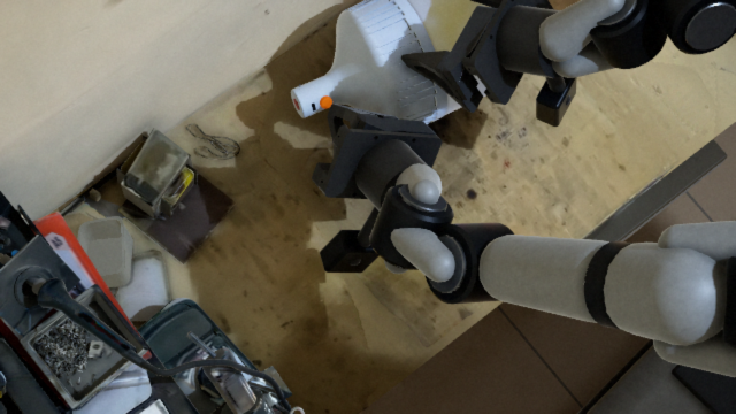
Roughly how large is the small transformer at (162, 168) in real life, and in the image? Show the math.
True span: about 6.8 cm
Opposite edges: (135, 204), (180, 147)
Span in the image = sqrt((180 - 135)^2 + (204 - 147)^2) = 73 px
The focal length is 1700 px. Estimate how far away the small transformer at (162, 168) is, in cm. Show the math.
Depth = focal length * true span / span in the image = 1700 * 6.8 / 73 = 158.4 cm
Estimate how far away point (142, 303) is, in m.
1.54
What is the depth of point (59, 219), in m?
1.42
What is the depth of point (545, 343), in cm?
235.4
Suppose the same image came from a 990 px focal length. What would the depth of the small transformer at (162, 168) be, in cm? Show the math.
Depth = focal length * true span / span in the image = 990 * 6.8 / 73 = 92.2 cm
